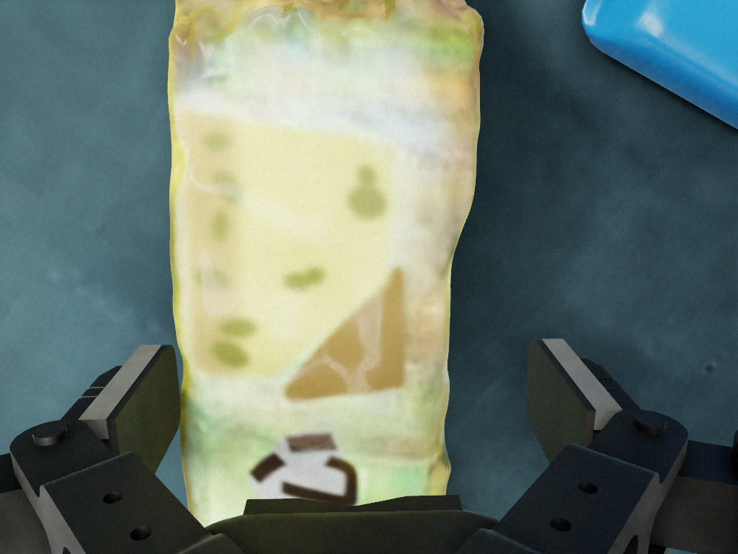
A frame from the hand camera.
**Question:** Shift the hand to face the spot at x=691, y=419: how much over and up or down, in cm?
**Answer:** 10.4 centimeters right, 3.0 centimeters down

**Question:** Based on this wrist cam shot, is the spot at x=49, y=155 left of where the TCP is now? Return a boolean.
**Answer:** True

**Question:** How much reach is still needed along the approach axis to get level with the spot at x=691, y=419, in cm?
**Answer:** 2.4 centimeters

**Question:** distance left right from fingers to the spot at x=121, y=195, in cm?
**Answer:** 6.1 centimeters left

